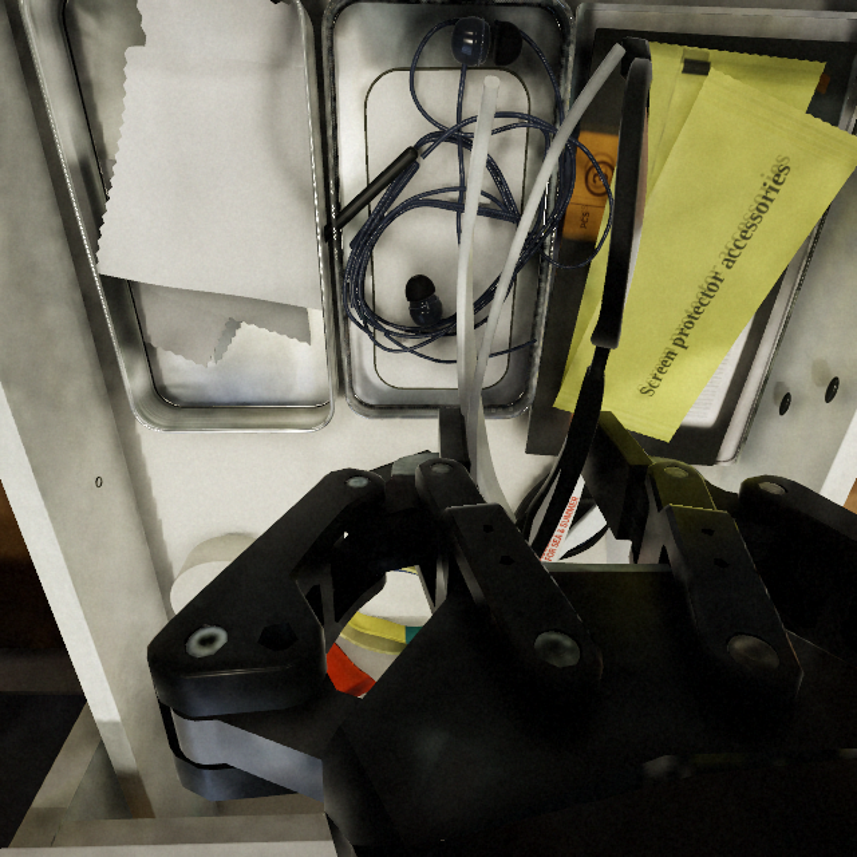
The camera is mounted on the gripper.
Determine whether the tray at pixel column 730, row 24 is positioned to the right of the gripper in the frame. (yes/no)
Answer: Yes.
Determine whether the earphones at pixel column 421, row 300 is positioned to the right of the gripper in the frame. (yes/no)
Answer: No.
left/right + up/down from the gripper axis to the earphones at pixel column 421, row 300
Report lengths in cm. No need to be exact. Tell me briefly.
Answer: Move the gripper 3 centimetres left and 3 centimetres up.
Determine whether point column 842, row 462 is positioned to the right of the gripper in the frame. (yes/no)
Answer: Yes.
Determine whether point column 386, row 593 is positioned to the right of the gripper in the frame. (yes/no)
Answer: No.
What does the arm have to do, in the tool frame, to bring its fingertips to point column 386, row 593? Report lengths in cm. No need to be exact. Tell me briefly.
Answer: Go 5 centimetres left, 14 centimetres down and 9 centimetres forward.
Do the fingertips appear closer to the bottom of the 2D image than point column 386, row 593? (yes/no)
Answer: No.
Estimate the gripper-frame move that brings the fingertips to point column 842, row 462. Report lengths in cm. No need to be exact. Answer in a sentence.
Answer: It's 13 centimetres right, 3 centimetres down and 3 centimetres forward in the gripper's frame.
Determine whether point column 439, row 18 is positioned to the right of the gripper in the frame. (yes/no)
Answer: No.
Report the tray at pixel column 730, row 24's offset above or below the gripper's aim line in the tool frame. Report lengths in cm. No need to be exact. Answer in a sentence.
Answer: The up/down offset of the tray at pixel column 730, row 24 from the tool axis, in the gripper's own frame, is 12 centimetres up.
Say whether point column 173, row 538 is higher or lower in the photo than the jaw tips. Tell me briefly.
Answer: Point column 173, row 538 is lower in the photo.
